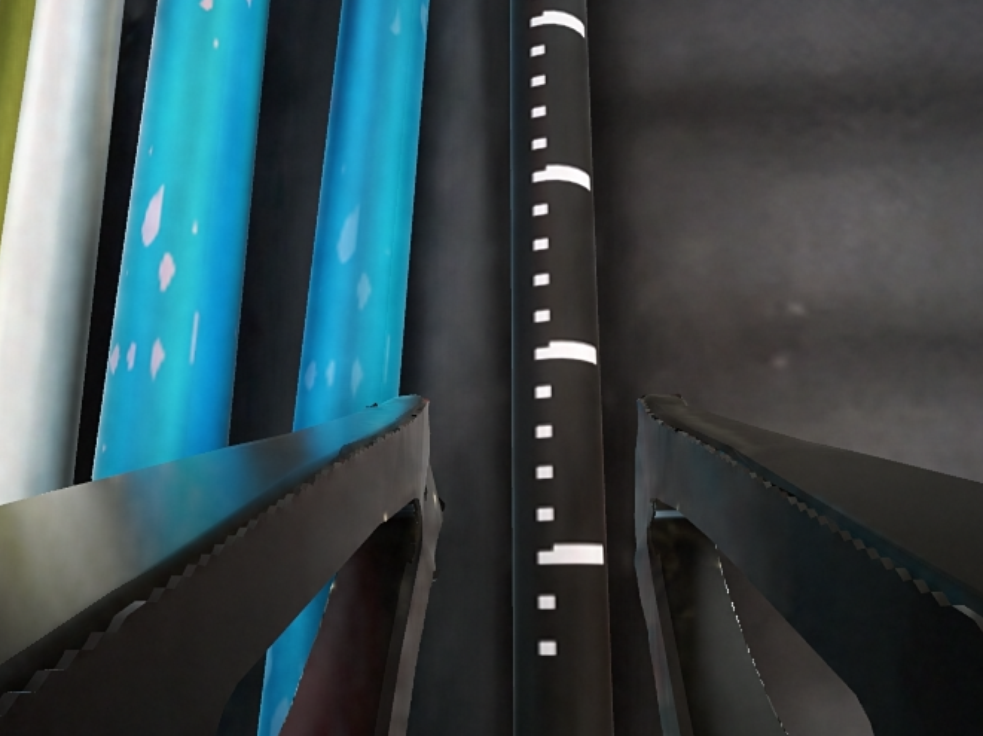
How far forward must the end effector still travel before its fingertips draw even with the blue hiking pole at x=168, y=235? 1.1 inches forward.
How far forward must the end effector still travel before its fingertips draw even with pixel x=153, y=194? 1.3 inches forward.
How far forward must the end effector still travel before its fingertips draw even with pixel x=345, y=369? 0.6 inches forward.
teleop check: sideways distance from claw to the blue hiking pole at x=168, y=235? Approximately 2.1 inches to the left.
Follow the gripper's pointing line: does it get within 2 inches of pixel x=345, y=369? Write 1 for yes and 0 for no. 1
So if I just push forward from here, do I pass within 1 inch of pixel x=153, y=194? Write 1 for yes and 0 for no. 0
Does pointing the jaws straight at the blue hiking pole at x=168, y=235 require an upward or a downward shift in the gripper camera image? Needs to go up.
